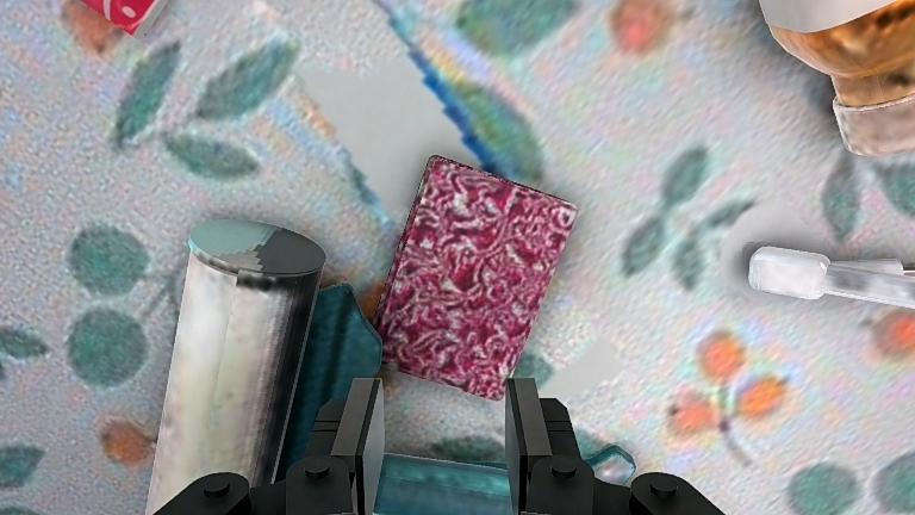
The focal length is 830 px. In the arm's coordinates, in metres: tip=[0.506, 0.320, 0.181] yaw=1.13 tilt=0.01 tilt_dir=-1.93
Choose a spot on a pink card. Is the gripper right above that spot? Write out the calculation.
Pink card: at (384, 299)
Where the gripper would land: (453, 259)
Gap right in the picture ≈ -0.028 m
Gap up in the picture ≈ -0.018 m
Picture right, in the arm's axes = (cos(yaw), sin(yaw)) = (cos(1.13), sin(1.13)) = (0.427, 0.904)
Picture up, in the arm's axes = (-sin(yaw), cos(yaw)) = (-0.904, 0.427)
Move = gap right × picture right + gap up × picture up = -0.028 × (0.427, 0.904) + (-0.018) × (-0.904, 0.427) = (0.004, -0.033) m
Target = tip + move = (0.506, 0.320) + (0.004, -0.033) = (0.510, 0.287) m
Length of the move = √(0.004² + (-0.033)²) = 0.033 m
Lined up (within 0.02 m)? 0.033 ≥ 0.02, so no
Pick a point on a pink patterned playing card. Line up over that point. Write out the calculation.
Pink patterned playing card: at (467, 333)
Where the gripper would land: (453, 259)
Gap right in the picture ≈ 0.005 m
Gap up in the picture ≈ -0.030 m
Picture right, in the arm's axes = (cos(yaw), sin(yaw)) = (cos(1.13), sin(1.13)) = (0.427, 0.904)
Picture up, in the arm's axes = (-sin(yaw), cos(yaw)) = (-0.904, 0.427)
Move = gap right × picture right + gap up × picture up = 0.005 × (0.427, 0.904) + (-0.030) × (-0.904, 0.427) = (0.029, -0.008) m
Target = tip + move = (0.506, 0.320) + (0.029, -0.008) = (0.535, 0.312) m
Length of the move = √(0.029² + (-0.008)²) = 0.030 m
Already lined up (within 0.02 m)? 0.030 ≥ 0.02, so no
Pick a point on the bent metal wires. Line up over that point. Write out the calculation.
Bent metal wires: at (765, 271)
Where the gripper would land: (453, 259)
Gap right in the picture ≈ 0.114 m
Gap up in the picture ≈ 0.001 m
Picture right, in the arm's axes = (cos(yaw), sin(yaw)) = (cos(1.13), sin(1.13)) = (0.427, 0.904)
Picture up, in the arm's axes = (-sin(yaw), cos(yaw)) = (-0.904, 0.427)
Move = gap right × picture right + gap up × picture up = 0.114 × (0.427, 0.904) + 0.001 × (-0.904, 0.427) = (0.048, 0.103) m
Target = tip + move = (0.506, 0.320) + (0.048, 0.103) = (0.554, 0.423) m
Length of the move = √(0.048² + 0.103²) = 0.114 m
Already lined up (within 0.02 m)? 0.114 ≥ 0.02, so no
